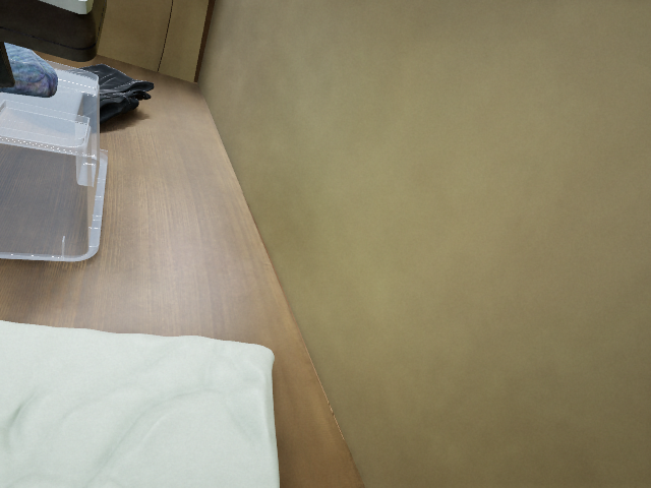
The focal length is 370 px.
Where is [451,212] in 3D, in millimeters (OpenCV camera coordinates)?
(92, -23, 274)

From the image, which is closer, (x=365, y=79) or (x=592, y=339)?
(x=592, y=339)

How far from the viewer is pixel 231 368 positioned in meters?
0.326

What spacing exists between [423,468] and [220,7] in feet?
3.836

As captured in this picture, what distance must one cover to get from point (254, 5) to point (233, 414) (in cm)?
77.4

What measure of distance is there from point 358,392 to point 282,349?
113mm

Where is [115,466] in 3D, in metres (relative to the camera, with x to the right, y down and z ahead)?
(-0.133, 0.141, 0.236)

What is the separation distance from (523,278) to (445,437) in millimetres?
127

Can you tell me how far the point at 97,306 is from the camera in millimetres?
381

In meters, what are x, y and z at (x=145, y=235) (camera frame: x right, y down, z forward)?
(-0.241, -0.012, 0.500)

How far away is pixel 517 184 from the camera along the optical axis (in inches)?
9.13

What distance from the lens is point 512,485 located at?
219 millimetres

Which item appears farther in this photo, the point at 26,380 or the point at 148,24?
the point at 148,24

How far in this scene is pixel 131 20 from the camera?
1043 millimetres

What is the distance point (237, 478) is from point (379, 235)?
21.9 centimetres

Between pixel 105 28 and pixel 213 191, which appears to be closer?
pixel 213 191

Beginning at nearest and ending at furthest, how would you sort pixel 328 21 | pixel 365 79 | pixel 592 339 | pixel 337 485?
pixel 592 339, pixel 337 485, pixel 365 79, pixel 328 21

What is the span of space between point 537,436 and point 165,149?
0.735 m

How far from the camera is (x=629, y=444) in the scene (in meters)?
0.174

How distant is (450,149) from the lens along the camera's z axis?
0.917ft

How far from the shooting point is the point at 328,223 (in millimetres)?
423

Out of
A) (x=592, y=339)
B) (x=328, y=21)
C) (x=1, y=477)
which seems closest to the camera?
(x=592, y=339)

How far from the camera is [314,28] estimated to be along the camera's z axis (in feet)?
1.634
